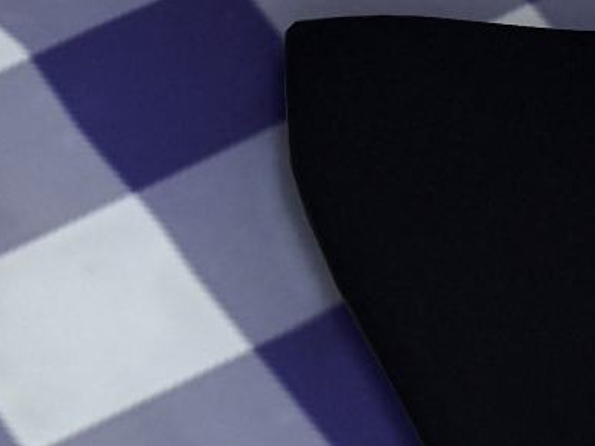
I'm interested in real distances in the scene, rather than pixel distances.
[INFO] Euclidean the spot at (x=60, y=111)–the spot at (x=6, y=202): 2.3 centimetres.
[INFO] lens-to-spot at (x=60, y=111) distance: 50.3 centimetres.
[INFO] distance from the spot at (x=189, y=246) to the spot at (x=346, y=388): 4.2 centimetres.
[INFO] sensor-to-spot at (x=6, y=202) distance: 49.0 centimetres.
